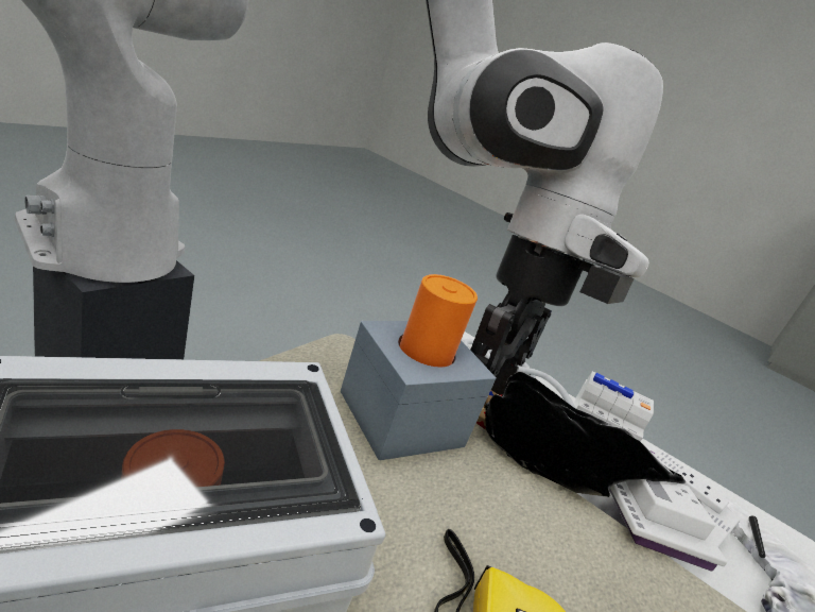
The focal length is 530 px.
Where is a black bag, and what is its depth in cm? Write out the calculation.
Position in the image: (514, 428)
Edges: (562, 485), (600, 418)
Apparent size = sqrt((600 - 562)**2 + (485 - 418)**2) = 77 px
Physical size ~ 7.4 cm
Depth = focal length * physical size / apparent size = 530 * 7.4 / 77 = 50.9 cm
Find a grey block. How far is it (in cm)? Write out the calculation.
Position in the image: (443, 417)
Edges: (345, 373), (477, 420)
Apparent size = sqrt((477 - 345)**2 + (420 - 373)**2) = 140 px
Physical size ~ 12.8 cm
Depth = focal length * physical size / apparent size = 530 * 12.8 / 140 = 48.5 cm
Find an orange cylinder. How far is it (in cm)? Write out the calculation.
Position in the image: (435, 301)
Edges: (420, 363), (454, 278)
Apparent size = sqrt((454 - 420)**2 + (363 - 278)**2) = 92 px
Physical size ~ 7.9 cm
Depth = focal length * physical size / apparent size = 530 * 7.9 / 92 = 45.5 cm
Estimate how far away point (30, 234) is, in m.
0.66
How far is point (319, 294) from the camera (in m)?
2.33
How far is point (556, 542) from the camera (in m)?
0.42
